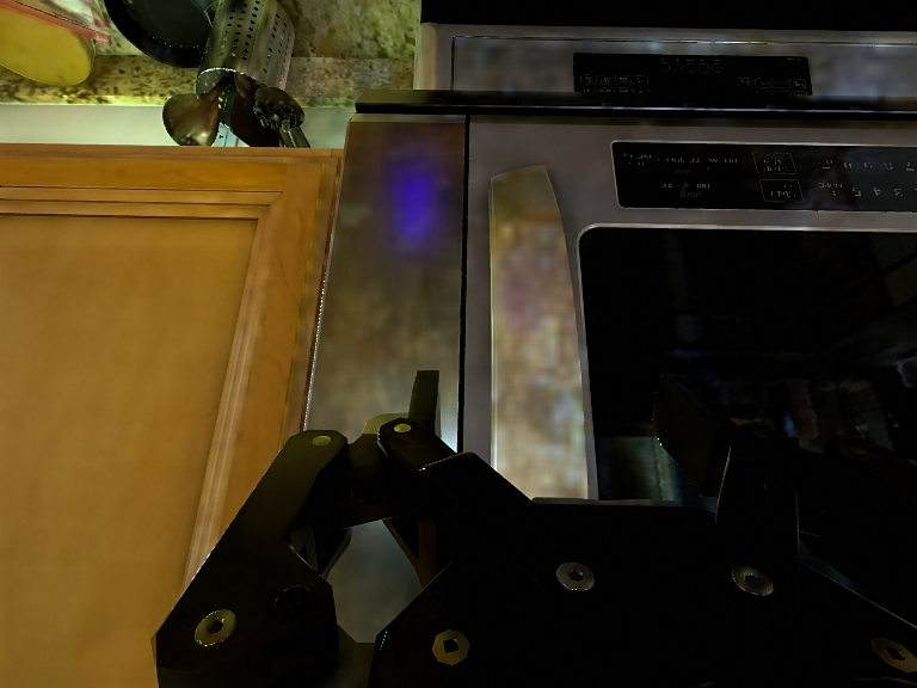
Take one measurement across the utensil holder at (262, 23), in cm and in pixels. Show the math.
Real size ≈ 13.8 cm
Opposite edges: (204, 51), (292, 51)
Apparent size = 292 - 204 = 88 px
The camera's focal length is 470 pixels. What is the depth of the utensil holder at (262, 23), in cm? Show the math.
Distance from the camera = focal length * real size / apparent size = 470 * 13.8 / 88 = 73.7 cm
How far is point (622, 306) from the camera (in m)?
0.247
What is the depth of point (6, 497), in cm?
29.6
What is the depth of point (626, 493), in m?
0.213
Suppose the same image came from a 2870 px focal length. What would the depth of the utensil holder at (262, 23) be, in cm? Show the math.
Distance from the camera = focal length * real size / apparent size = 2870 * 13.8 / 88 = 450.1 cm
